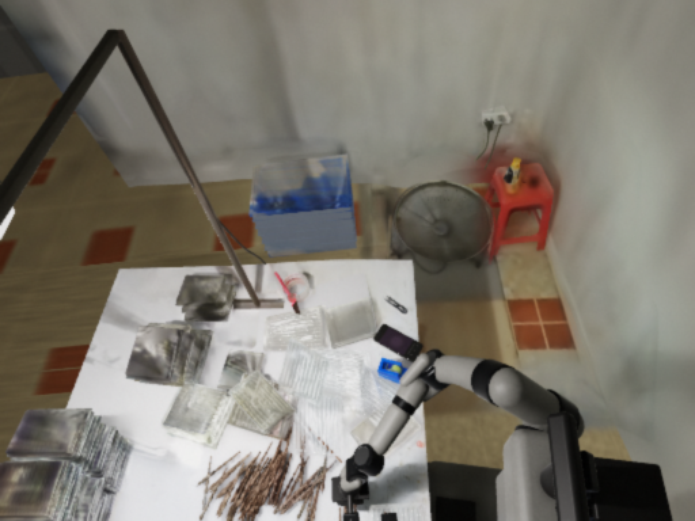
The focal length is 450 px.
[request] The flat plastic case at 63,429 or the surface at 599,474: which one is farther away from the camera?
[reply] The flat plastic case at 63,429 is deeper.
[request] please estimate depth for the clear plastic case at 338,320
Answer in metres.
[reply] It's roughly 1.61 m from the lens.
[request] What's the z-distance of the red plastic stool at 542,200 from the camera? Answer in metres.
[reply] 2.28 m.
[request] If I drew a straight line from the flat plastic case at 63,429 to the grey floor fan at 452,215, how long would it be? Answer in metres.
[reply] Roughly 1.84 m in a straight line.
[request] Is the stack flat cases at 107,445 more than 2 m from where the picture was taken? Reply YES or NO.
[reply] NO
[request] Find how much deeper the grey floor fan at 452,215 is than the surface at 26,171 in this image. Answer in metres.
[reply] About 1.67 m further away.
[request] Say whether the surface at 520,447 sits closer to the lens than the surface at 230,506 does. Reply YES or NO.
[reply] YES
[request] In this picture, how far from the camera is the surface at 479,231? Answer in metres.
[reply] Its depth is about 2.34 m.
